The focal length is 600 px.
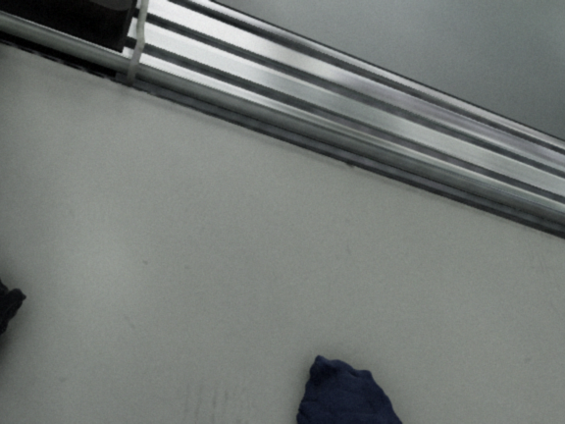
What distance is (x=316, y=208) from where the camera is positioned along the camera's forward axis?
1.136 ft

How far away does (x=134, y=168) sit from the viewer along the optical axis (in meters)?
0.31

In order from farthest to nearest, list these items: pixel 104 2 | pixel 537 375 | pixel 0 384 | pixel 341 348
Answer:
pixel 537 375 > pixel 104 2 > pixel 341 348 > pixel 0 384

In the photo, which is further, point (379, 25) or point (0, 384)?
point (379, 25)

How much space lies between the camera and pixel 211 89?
35.1 centimetres

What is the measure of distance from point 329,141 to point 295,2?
0.13 m

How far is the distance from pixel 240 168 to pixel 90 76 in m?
0.10

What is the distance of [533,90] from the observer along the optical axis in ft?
1.75

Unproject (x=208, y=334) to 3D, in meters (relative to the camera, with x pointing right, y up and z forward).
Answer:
(-0.033, -0.055, 0.268)

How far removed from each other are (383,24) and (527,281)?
233mm

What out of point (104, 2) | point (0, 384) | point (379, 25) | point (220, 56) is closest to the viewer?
point (0, 384)

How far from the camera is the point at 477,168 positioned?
17.00 inches

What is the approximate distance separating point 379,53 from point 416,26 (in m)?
0.08

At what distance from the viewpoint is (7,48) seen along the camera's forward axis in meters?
0.32

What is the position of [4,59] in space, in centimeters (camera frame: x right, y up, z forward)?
(-14.6, 8.0, 31.2)

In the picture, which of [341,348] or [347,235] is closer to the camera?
[341,348]

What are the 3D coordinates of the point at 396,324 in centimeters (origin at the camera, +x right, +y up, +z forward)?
(6.0, -5.9, 32.0)

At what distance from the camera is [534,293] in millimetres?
385

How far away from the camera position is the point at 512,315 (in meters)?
0.36

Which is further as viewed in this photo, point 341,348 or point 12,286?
point 341,348

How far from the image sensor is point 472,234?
1.296ft

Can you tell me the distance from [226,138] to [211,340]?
12.9 cm

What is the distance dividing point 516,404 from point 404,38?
296 mm
